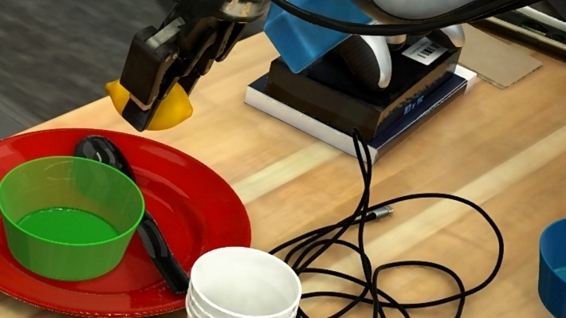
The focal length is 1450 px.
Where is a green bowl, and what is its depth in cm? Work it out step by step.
Position in the image: (53, 237)
Endpoints: (2, 218), (141, 218)
Apparent span = 141 − 2 = 139 px
Actual span ≈ 11.5 cm
Depth = focal length × actual span / apparent span = 1450 × 11.5 / 139 = 120.0 cm
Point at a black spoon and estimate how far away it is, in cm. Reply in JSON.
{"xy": [176, 273], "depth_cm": 115.2}
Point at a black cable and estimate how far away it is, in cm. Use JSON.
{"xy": [377, 209], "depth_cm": 129.3}
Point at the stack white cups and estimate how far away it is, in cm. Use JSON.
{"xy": [257, 311], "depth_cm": 106.6}
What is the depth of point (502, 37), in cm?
159.8
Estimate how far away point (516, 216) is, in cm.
132.4
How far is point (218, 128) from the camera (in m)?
1.38
